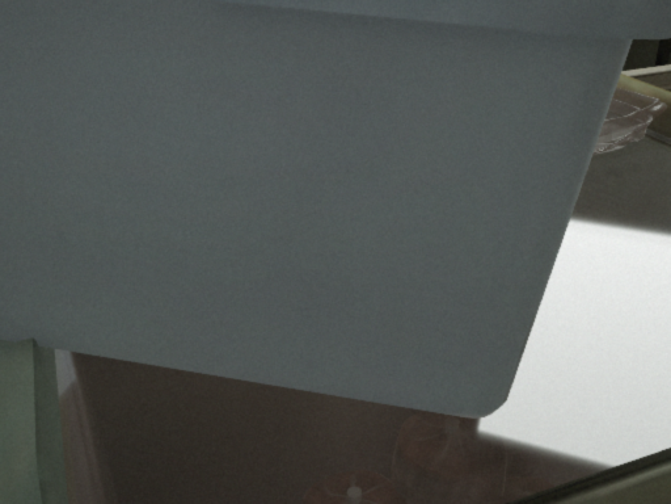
Let me know the depth of the point at (8, 229). Measure in meters. Digits only.
Answer:
0.334
In three-dimensional space, how far apart are the point at (320, 54) and the point at (8, 229)? Measure in meters. Digits only.
Answer:
0.166
Estimate, in the real 3D scene, the distance from the point at (374, 361) to the point at (509, 189). Measure in meters. Digits only.
Answer:
0.100
Let me know the depth of the point at (455, 83). Measure in meters. Digits only.
Answer:
0.262
Which one's further back, the point at (36, 488) or the point at (527, 9)?
Answer:
point at (36, 488)
What's the depth to the point at (509, 189)? Measure in meters. Digits only.
Answer:
0.278
